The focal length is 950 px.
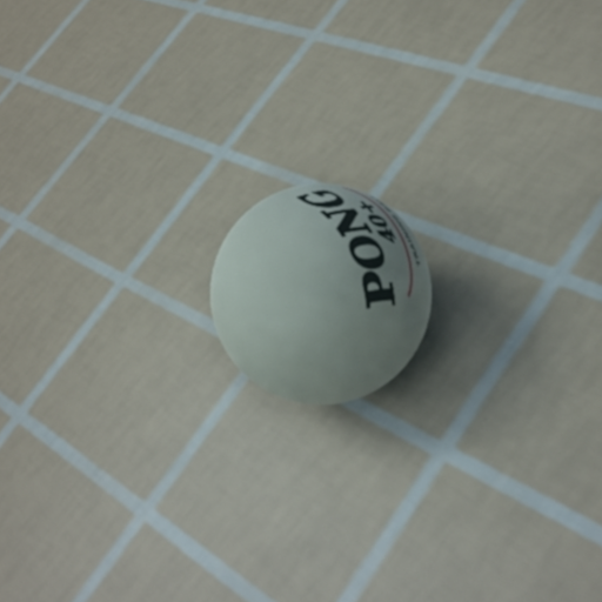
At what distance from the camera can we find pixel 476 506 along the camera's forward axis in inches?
6.33

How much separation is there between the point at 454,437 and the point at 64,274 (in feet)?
0.378

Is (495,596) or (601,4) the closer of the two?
(495,596)

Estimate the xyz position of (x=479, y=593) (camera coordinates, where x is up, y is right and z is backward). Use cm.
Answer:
(-4.8, 2.9, -15.2)

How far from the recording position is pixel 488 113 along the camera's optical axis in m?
0.208

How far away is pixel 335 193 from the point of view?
0.164m

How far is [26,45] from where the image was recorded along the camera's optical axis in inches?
12.06

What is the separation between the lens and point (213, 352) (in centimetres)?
20.4

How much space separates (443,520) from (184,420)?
62 millimetres

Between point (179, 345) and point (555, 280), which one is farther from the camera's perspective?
point (179, 345)

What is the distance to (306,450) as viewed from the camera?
0.181 m

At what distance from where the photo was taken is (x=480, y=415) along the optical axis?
0.557ft

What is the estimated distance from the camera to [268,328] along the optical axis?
6.16 inches

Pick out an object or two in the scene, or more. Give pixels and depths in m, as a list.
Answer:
- white table tennis ball (308, 275): 0.154 m

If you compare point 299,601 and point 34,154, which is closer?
point 299,601

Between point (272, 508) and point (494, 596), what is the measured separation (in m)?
0.046

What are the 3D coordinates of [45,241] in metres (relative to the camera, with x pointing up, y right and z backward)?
(0.015, -0.066, -0.249)

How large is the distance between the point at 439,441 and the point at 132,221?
106 mm
